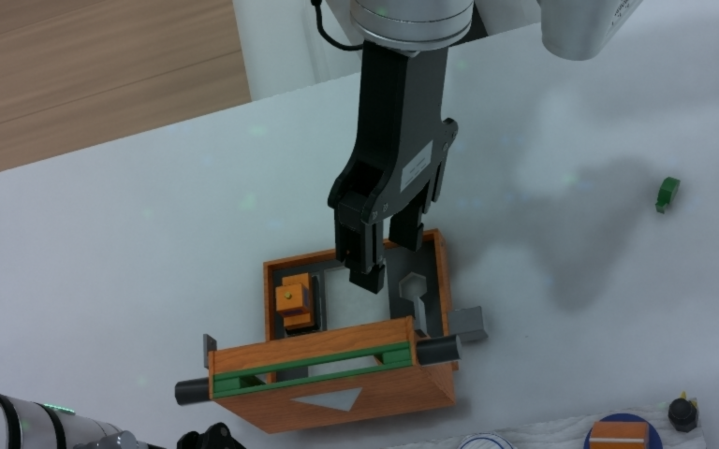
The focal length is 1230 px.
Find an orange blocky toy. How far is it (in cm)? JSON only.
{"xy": [302, 296], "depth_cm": 77.1}
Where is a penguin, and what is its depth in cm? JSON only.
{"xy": [678, 410], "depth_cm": 63.3}
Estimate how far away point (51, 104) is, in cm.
193.4
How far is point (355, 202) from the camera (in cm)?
59.5
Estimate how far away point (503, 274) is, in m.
0.770
